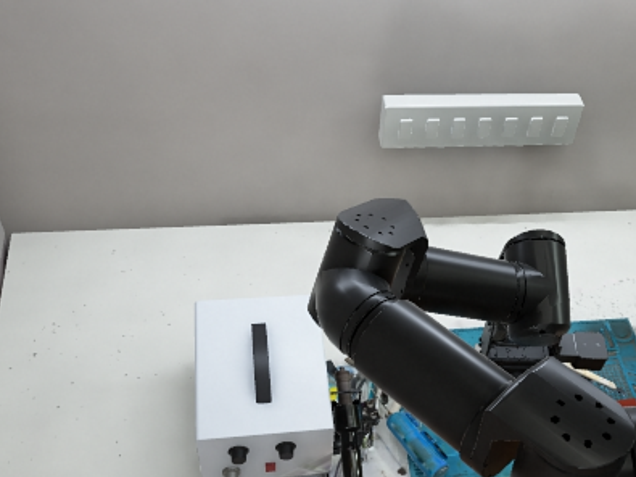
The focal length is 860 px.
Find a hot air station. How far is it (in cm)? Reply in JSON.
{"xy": [250, 408], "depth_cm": 119.1}
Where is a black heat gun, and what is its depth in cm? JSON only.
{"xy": [350, 453], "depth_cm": 120.1}
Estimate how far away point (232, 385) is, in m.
1.211
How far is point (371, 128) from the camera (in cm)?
148.0
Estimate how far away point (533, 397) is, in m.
0.698
